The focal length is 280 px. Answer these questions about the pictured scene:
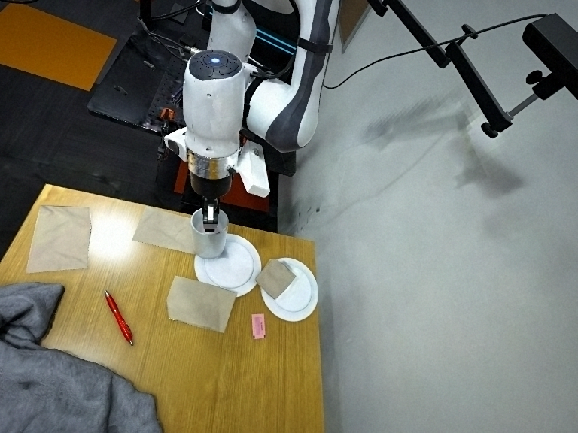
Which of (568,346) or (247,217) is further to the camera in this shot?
(247,217)

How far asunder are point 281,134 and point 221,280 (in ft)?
1.523

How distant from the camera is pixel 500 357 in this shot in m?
0.516

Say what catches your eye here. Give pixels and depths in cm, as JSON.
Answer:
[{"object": "white round plate", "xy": [240, 264], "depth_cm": 78.6}, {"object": "pink packet", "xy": [259, 323], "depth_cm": 73.9}, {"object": "beige napkin", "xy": [159, 226], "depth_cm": 74.9}]

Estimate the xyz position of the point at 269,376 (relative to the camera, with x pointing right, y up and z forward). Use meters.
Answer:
(-0.049, -0.397, 0.689)

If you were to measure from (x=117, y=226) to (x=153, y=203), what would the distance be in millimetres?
951

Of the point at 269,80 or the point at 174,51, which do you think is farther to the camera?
the point at 174,51

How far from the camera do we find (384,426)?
2.348ft

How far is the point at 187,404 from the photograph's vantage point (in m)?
0.595

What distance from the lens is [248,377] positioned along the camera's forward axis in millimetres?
669

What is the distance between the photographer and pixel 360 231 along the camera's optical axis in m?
1.006

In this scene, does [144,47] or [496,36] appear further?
[144,47]

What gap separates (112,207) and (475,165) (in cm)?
90.3

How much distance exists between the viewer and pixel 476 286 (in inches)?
23.06

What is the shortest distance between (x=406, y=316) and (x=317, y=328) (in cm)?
24.6

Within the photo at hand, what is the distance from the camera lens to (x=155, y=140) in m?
1.793

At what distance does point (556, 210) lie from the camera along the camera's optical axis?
0.491 meters

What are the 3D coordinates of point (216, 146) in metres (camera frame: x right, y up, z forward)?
(-0.112, 0.107, 0.429)
